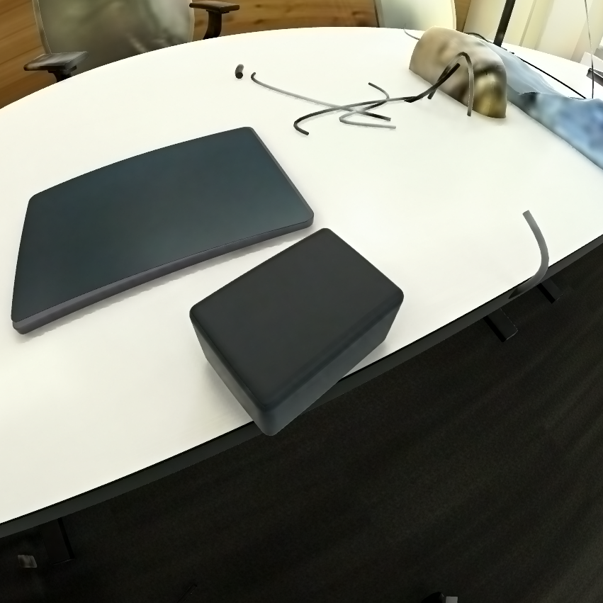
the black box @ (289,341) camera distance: 15.5 centimeters
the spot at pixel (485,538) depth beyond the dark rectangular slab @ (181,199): 45.5 centimeters
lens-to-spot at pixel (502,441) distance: 88.9 centimeters
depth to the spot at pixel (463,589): 65.1 centimeters
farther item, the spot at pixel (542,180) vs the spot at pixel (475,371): the spot at pixel (475,371)
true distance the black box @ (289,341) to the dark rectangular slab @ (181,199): 17.9 centimeters
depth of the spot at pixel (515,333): 109.2 centimeters
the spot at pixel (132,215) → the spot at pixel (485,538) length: 103.1 centimeters
